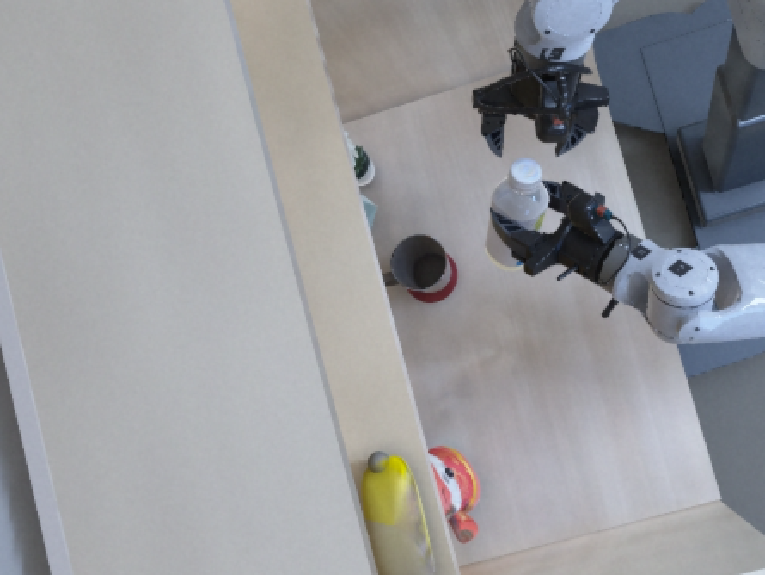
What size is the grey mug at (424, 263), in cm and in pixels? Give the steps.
True size ≈ 9.6 cm
Edge pixels: (390, 259), (450, 266)
Apparent size = √((450 - 390)² + (266 - 259)²) = 60 px
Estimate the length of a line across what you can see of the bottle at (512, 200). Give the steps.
True size ≈ 7.1 cm
Edge pixels: (491, 194), (546, 210)
Apparent size = √((546 - 491)² + (210 - 194)²) = 57 px
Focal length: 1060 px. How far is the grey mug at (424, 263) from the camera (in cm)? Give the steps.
Distance from the camera = focal length · true size / apparent size = 1060 · 9.6 / 60 = 169.6 cm
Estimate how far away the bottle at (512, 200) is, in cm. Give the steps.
Distance from the camera = focal length · true size / apparent size = 1060 · 7.1 / 57 = 132.0 cm
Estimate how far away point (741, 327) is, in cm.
123.4
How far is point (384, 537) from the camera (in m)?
1.124
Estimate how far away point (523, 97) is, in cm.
112.0
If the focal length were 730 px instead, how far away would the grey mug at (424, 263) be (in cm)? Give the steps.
Distance from the camera = focal length · true size / apparent size = 730 · 9.6 / 60 = 116.8 cm
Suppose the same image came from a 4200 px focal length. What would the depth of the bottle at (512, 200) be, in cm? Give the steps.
Distance from the camera = focal length · true size / apparent size = 4200 · 7.1 / 57 = 523.2 cm
